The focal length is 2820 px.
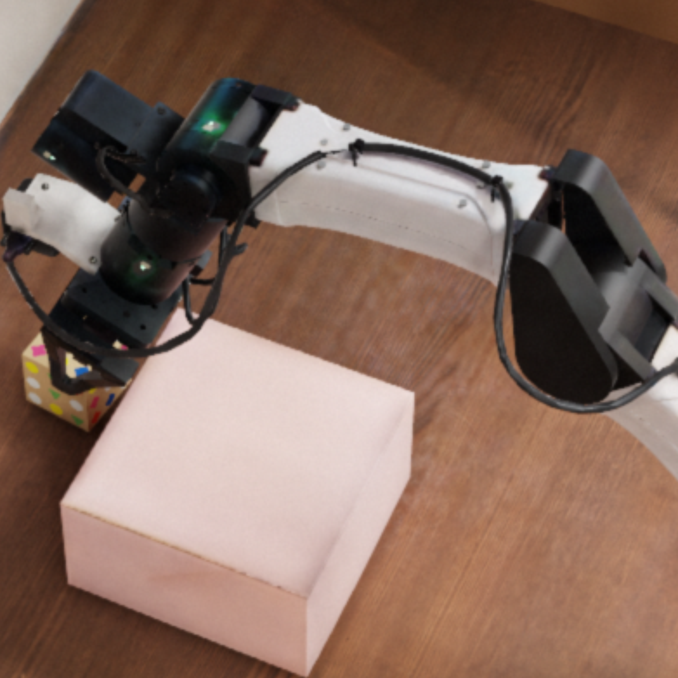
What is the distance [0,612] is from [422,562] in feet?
0.966

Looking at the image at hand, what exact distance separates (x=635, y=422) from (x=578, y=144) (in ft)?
1.774

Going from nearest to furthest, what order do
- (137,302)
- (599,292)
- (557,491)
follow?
(599,292) → (137,302) → (557,491)

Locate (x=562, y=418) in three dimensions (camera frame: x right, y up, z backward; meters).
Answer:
(0.162, -0.058, -2.043)

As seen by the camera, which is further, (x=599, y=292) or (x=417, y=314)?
(x=417, y=314)

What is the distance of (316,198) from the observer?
5.531 ft

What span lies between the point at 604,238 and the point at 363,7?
652 millimetres

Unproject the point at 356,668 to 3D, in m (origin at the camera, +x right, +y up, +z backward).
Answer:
(0.012, -0.224, -1.913)

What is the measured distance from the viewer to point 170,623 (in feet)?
6.326

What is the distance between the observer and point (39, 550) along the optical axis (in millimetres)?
1966

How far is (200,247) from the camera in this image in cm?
179.1

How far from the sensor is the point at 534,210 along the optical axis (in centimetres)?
163.3

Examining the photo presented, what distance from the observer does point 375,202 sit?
1666mm

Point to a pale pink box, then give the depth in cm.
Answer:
(189, 465), 188.7 cm

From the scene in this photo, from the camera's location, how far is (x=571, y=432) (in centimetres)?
203.6

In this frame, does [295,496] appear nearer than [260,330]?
Yes

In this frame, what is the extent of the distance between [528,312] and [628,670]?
37.6 centimetres

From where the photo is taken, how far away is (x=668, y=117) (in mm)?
2224
